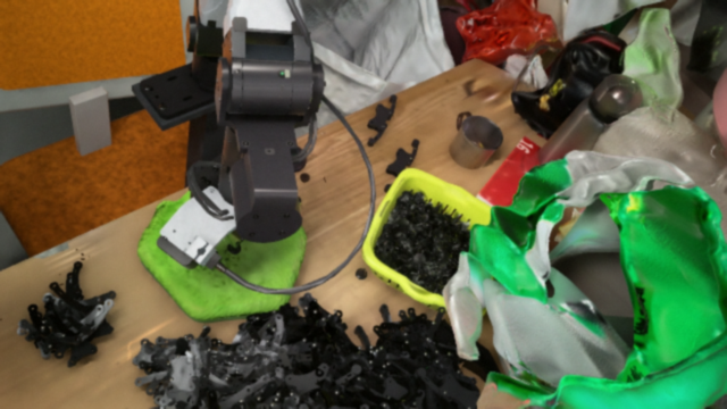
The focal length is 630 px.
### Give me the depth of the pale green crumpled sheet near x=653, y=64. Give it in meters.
0.953 m

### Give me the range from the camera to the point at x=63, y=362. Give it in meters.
0.671 m

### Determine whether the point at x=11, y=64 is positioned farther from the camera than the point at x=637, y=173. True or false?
True

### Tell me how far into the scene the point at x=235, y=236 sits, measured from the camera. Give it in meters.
0.655 m

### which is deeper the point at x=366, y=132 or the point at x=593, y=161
The point at x=366, y=132

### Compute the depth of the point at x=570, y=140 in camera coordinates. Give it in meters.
0.953 m

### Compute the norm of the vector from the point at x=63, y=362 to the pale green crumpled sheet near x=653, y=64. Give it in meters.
0.896 m

